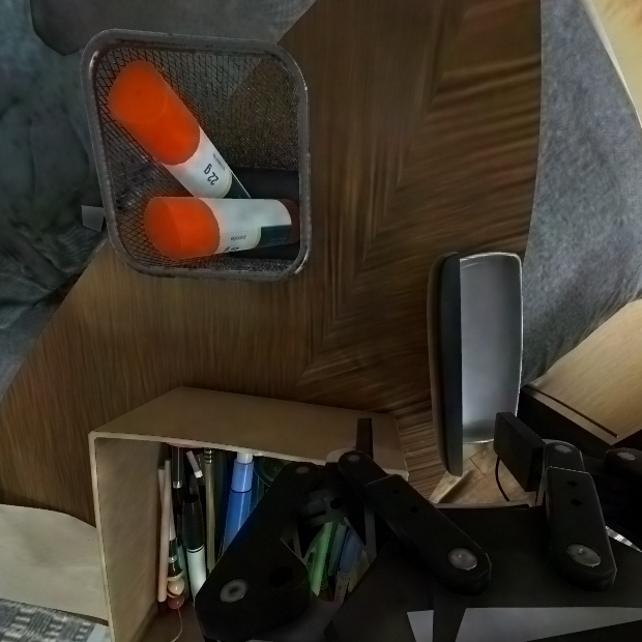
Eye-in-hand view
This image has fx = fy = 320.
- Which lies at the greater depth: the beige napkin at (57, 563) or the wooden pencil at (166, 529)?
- The beige napkin is further.
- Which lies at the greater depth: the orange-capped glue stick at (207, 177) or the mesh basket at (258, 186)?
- The mesh basket is further.
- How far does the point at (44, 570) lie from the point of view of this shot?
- Roughly 34.3 cm from the viewpoint.
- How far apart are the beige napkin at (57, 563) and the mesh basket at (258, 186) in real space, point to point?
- Looks like 44.4 cm.
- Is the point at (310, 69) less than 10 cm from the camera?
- No
